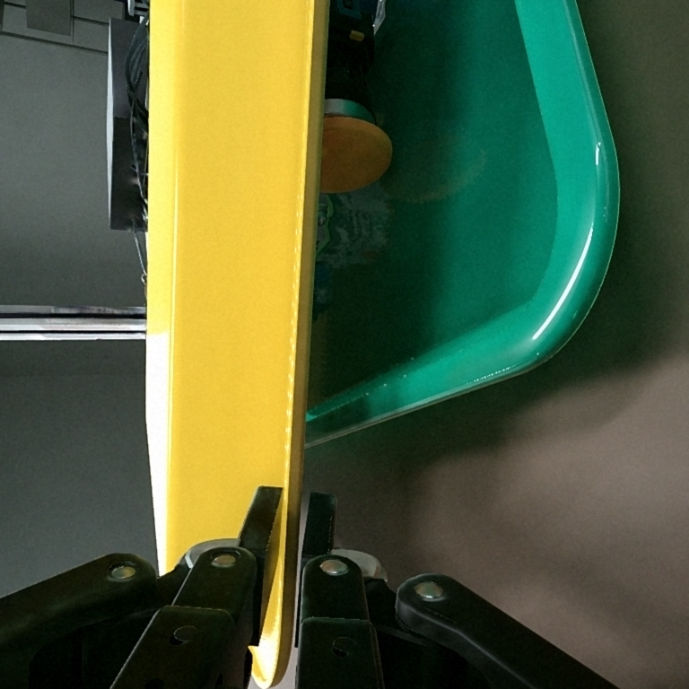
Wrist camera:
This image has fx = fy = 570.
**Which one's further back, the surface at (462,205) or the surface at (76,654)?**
the surface at (462,205)

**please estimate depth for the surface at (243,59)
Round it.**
14 centimeters

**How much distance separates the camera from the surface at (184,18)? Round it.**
14 centimeters

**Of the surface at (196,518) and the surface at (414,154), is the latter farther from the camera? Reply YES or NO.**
YES

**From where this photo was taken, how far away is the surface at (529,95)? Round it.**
14 centimeters

